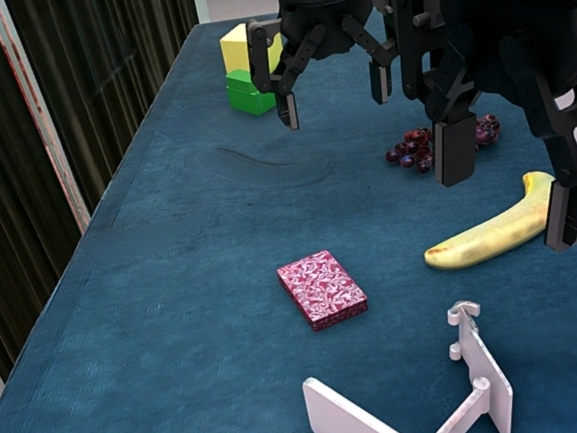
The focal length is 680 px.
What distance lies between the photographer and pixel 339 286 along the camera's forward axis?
668mm

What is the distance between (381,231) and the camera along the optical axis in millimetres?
755

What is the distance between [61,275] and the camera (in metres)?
1.470

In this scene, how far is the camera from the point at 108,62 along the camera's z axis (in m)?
1.565

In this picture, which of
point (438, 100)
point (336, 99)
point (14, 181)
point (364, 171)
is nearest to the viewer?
point (438, 100)

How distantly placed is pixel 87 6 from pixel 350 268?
1.054 metres

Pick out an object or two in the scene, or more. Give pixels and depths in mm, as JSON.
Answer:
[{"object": "white stand", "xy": [328, 410], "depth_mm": 510}, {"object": "dark red grapes", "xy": [419, 139], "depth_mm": 837}, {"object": "yellow banana", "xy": [488, 234], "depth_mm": 682}]

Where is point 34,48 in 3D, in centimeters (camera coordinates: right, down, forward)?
(-52.3, -34.6, 137.9)

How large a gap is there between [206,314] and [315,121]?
0.397 meters

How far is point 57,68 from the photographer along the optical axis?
143.9 cm

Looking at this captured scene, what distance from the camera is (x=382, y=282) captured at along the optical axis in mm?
687

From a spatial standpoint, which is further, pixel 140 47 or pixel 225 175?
pixel 140 47

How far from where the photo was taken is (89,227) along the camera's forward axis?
84.9cm

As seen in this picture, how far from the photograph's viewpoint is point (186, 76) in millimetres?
1195

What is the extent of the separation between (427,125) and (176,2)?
1020 millimetres

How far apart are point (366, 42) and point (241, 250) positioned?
0.282 meters

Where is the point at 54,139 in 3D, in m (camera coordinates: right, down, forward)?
(-0.508, -0.167, 1.457)

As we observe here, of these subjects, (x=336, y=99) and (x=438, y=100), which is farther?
(x=336, y=99)
